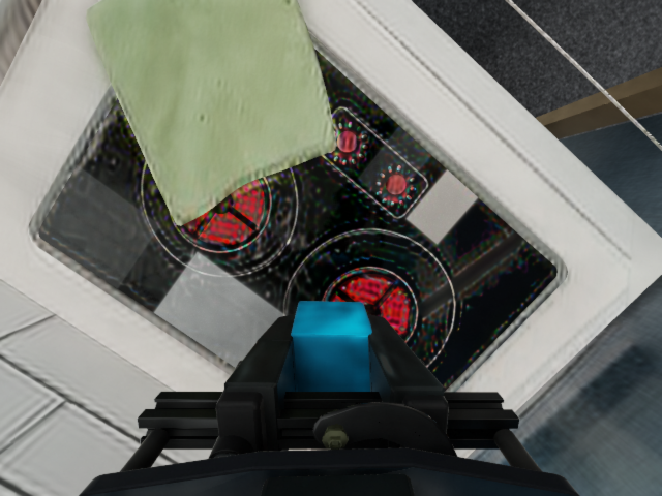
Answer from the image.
10 inches — is the green cloth @ (174,79) closer than that to the camera? (Y/N)
Answer:
Y.
Compute the norm of the vector from point (218,82) to the green cloth @ (174,79). Give it in inches. A rough figure will do.
Answer:
I get 1 inch.
Checking: how far is point (313,440) from my camera right now in inches? A rough figure will do.
Answer:
The camera is 3 inches from point (313,440).
Along the viewing direction, how far away is point (296,429) in inches? A rough figure will do.
Answer:
That's 3 inches.
Is point (251,161) farther from the camera than point (451,450), or is it the other way around?
Answer:
Point (251,161) is the farther one.
Give me the depth of point (218,82). Give it in inches. A rough figure will do.
Answer:
The depth is 5 inches.
what is distance of point (194,86) to the camera
Give it in inches. A rough figure will do.
Answer:
5 inches, roughly.
